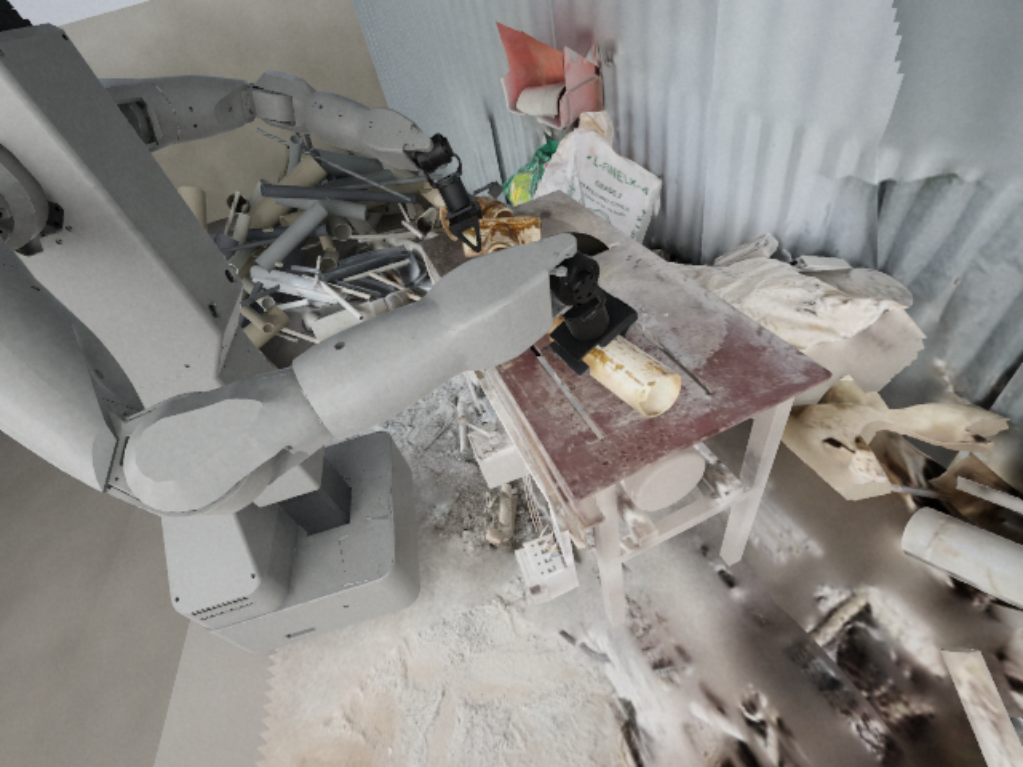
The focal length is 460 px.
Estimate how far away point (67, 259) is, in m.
0.657
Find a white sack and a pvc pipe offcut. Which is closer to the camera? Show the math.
White sack: pixel (627, 202), depth ≈ 153.8 cm
Pvc pipe offcut: pixel (964, 560), depth ≈ 81.3 cm
Compare the depths: 81.3 < 153.8
Answer: pvc pipe offcut
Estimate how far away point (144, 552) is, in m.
1.634
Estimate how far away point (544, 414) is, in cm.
76.2
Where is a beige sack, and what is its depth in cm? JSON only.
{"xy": [820, 432], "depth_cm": 96.1}
